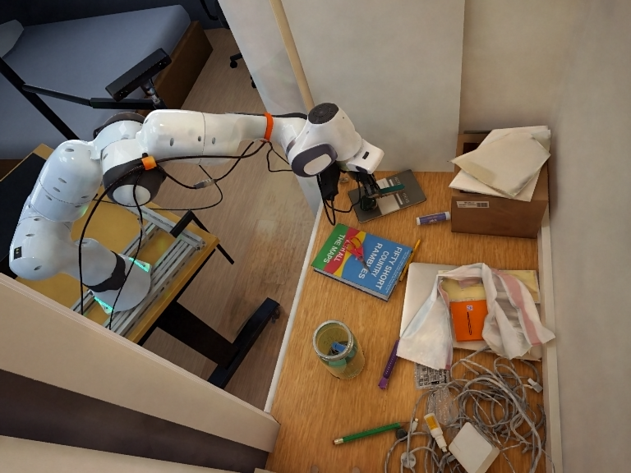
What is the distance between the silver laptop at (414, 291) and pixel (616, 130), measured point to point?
0.569 metres
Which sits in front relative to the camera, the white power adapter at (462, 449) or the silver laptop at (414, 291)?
The white power adapter
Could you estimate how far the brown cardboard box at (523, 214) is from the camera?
0.991 metres
